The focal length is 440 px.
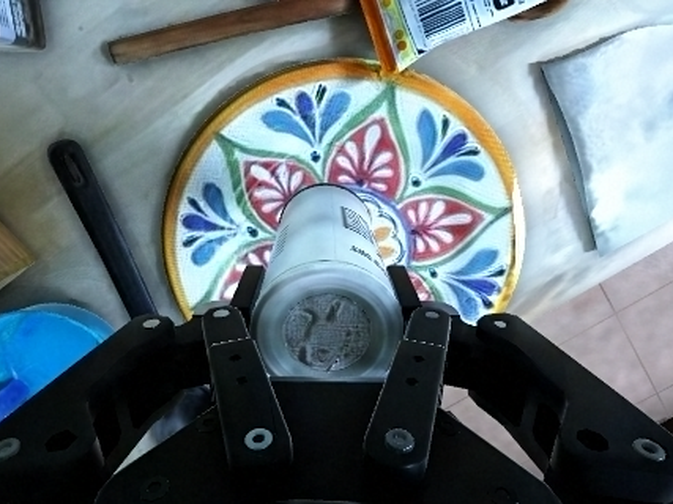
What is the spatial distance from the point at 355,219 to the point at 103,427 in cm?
11.9

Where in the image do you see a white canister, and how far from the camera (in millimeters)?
(323, 227), 168 millimeters

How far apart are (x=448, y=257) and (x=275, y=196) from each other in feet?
0.457

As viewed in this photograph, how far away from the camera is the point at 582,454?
0.085 metres

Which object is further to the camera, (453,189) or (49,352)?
(49,352)

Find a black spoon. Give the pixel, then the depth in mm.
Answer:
(87, 203), 312 mm

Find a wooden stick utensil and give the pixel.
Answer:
(172,40)

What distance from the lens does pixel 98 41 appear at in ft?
0.944

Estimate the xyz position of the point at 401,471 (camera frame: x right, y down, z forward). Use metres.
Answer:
(0.011, 0.038, 0.077)

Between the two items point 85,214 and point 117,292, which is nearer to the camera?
point 85,214

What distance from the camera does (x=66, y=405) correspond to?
0.309 feet

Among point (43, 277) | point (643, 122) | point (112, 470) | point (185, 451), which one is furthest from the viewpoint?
point (43, 277)

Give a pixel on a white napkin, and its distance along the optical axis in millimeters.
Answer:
(653, 106), 308 millimeters

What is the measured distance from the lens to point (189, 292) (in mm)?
330

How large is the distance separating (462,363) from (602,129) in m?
0.259

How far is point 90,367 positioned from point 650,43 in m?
0.373

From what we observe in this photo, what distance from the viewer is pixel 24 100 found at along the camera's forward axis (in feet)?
0.973

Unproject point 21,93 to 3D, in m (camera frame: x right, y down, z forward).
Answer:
(-0.215, -0.108, 0.295)

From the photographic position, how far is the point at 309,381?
0.106 meters

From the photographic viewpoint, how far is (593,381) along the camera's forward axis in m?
0.104

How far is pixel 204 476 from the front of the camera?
0.080 m
